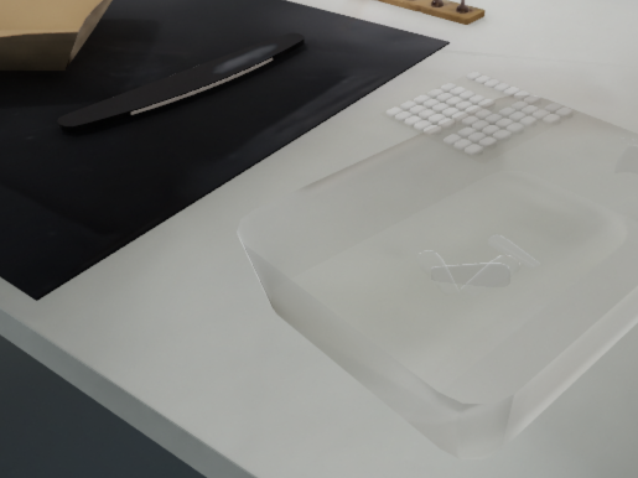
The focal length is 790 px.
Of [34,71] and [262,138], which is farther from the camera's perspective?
[34,71]

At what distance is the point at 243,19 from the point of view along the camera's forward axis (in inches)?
23.14

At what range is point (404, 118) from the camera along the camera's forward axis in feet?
1.476

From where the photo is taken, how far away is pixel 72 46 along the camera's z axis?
0.485 m

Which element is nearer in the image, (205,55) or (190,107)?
(190,107)

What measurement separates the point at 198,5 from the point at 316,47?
12.8 cm

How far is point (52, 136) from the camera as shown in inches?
17.79

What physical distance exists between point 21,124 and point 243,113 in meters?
0.129

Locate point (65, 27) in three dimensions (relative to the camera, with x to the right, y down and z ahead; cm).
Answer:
(-18.2, -15.1, 57.5)

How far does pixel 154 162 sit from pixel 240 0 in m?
0.246

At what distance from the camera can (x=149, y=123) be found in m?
0.460

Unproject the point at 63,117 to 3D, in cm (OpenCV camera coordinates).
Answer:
(-14.6, -7.0, 45.8)

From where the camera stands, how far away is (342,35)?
555 mm

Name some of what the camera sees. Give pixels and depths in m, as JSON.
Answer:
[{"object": "clear plastic container", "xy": [636, 229], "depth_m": 0.352}]

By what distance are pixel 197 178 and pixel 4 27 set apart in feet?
0.871

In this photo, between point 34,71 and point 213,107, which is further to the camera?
point 34,71

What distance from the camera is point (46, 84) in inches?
20.03

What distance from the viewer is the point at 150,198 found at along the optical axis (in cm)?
39.5
